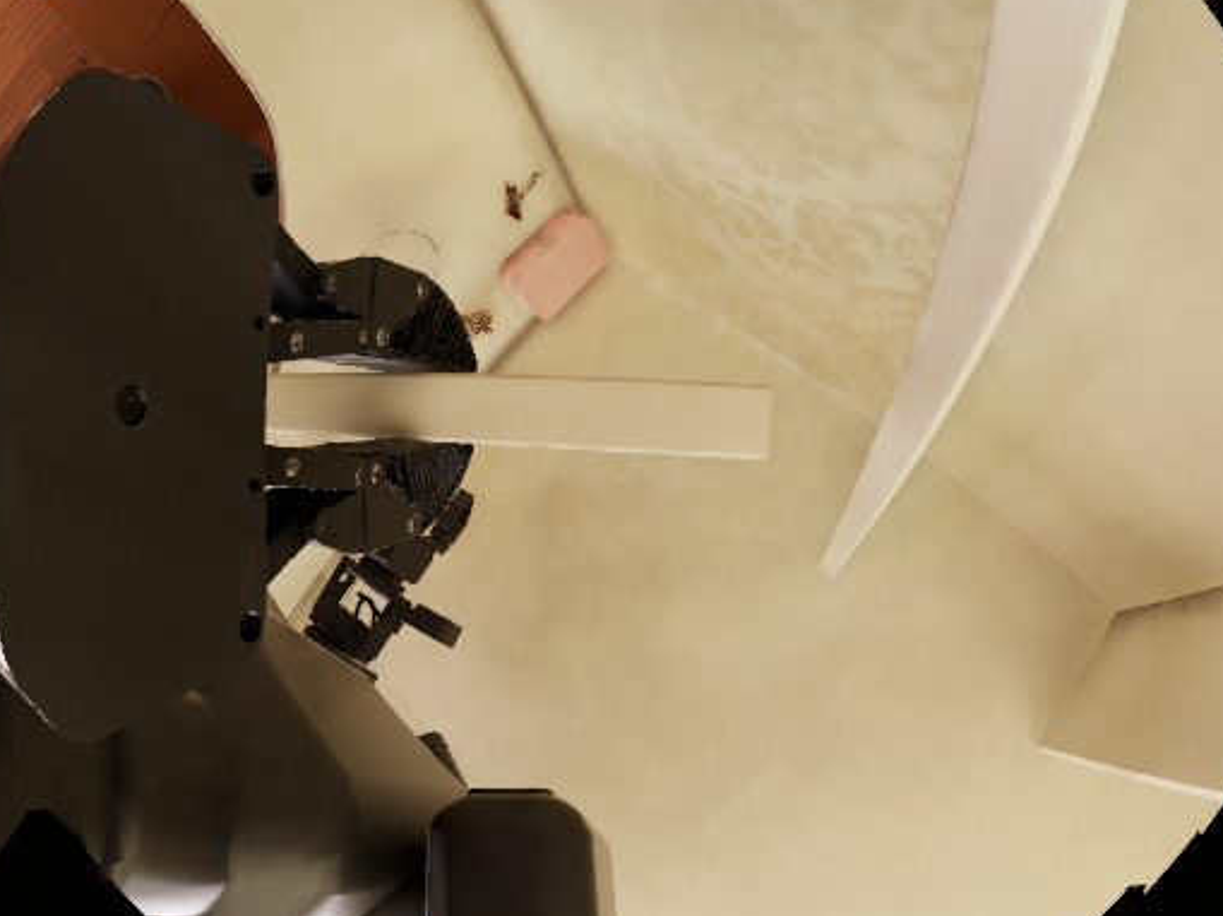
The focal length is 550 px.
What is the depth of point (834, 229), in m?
0.437
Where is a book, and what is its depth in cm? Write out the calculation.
Position in the image: (546, 424)
Edge pixels: (516, 444), (520, 375)
Apparent size = √((520 - 516)² + (444 - 375)²) = 69 px
Physical size ≈ 1.9 cm
Distance = focal length · physical size / apparent size = 550 · 1.9 / 69 = 15.1 cm
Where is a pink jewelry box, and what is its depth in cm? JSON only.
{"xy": [541, 270], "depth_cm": 76.4}
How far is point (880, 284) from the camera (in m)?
0.450
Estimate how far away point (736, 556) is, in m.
0.663
